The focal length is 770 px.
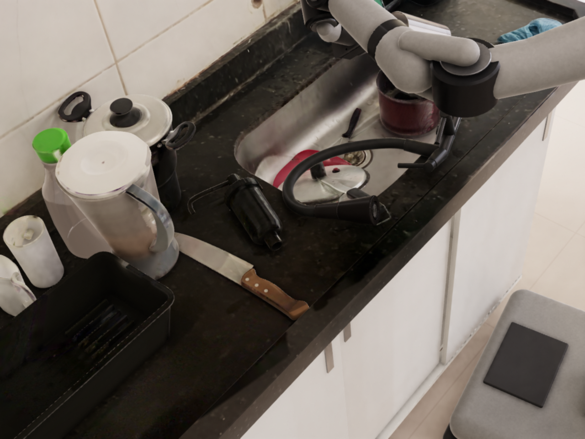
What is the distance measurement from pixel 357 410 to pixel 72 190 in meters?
0.886

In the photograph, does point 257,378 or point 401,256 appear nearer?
point 257,378

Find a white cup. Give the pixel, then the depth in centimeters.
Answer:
(31, 237), 127.8 centimeters

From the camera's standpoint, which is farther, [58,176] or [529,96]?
[529,96]

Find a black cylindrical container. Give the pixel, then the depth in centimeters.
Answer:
(238, 192), 131.4 centimeters

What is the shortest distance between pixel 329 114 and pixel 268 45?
0.703 ft

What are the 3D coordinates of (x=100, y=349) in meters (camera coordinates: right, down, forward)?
(-0.297, 0.201, 1.183)

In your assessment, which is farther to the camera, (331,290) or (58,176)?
(331,290)

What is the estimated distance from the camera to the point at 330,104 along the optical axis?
5.604 ft

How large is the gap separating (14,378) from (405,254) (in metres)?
0.650

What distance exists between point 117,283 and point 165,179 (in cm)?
19.6

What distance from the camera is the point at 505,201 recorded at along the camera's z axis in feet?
5.793

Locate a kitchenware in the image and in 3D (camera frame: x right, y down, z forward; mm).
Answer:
(95, 171), at (-289, -70, 1125)

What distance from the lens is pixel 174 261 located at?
129.3 centimetres

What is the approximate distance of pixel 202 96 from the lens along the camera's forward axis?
5.002ft

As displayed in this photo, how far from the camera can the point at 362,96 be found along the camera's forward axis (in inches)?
69.97

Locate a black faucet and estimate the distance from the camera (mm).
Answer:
(415, 147), 1405 mm

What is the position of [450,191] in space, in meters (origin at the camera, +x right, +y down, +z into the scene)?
(0.275, -0.049, 1.331)

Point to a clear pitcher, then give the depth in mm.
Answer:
[144, 229], 1193 mm

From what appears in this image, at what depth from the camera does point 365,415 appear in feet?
5.772

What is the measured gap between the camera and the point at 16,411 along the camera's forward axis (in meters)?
1.136

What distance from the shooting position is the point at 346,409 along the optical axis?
5.387 ft
